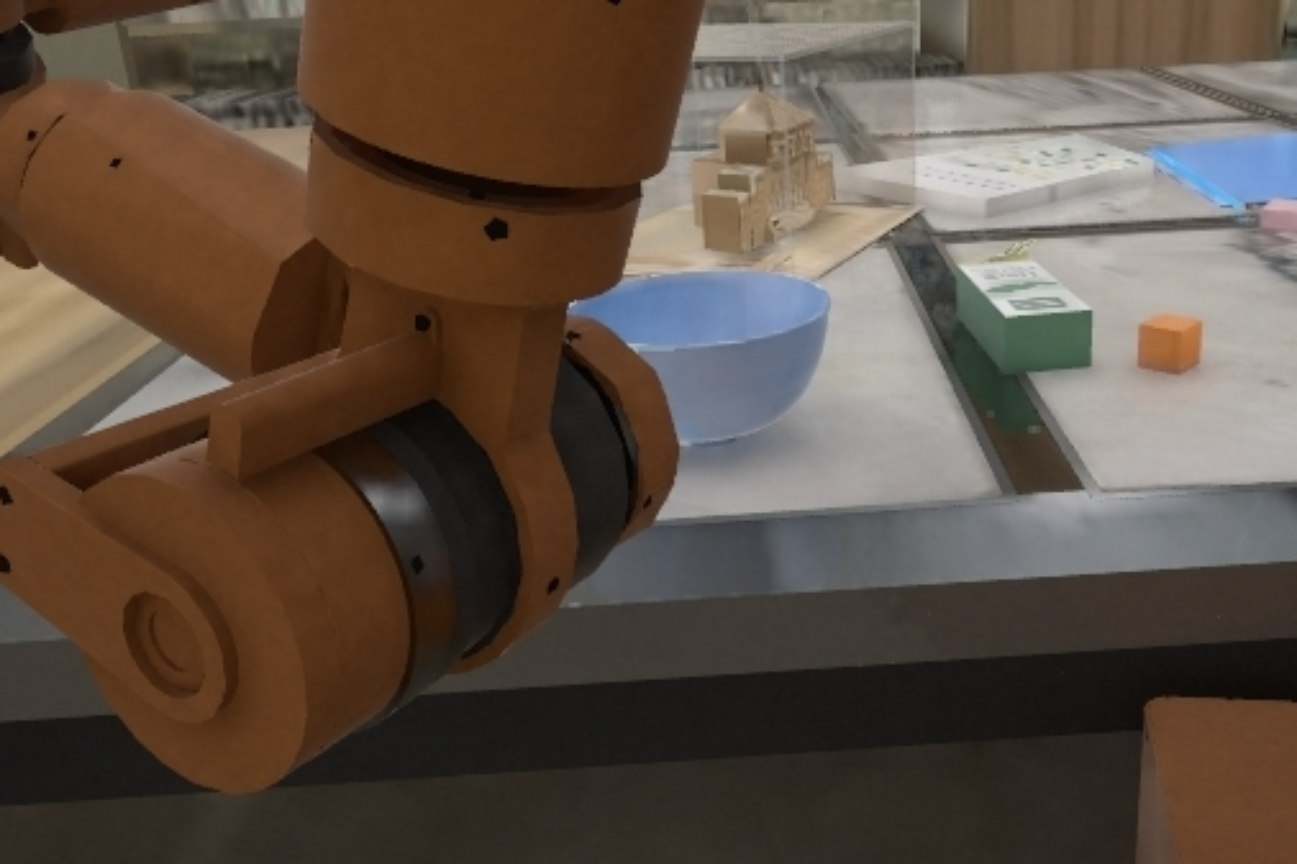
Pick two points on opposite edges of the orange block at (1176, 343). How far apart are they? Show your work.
True size ≈ 4.0 cm
Endpoints: (1138, 343), (1202, 343)
Apparent size = 1202 - 1138 = 64 px
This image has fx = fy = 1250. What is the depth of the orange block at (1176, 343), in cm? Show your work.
Distance from the camera = focal length * true size / apparent size = 1250 * 4.0 / 64 = 78.1 cm
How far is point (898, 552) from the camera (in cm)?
57.5
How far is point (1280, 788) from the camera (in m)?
0.48
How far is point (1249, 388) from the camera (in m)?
0.75
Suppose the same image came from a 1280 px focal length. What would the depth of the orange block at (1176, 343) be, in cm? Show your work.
Distance from the camera = focal length * true size / apparent size = 1280 * 4.0 / 64 = 80.0 cm
